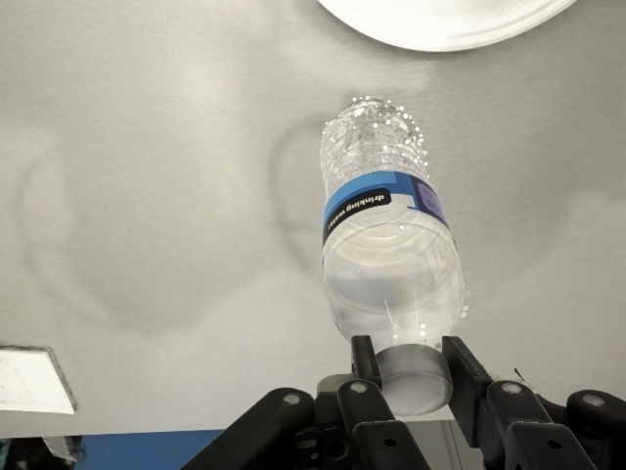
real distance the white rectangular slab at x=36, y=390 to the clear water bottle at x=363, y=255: 55.2cm
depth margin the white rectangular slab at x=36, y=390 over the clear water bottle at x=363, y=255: 36.8cm
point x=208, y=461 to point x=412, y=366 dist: 7.6cm
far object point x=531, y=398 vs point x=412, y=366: point x=412, y=366
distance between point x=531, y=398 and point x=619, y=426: 1.9cm
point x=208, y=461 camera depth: 8.9cm
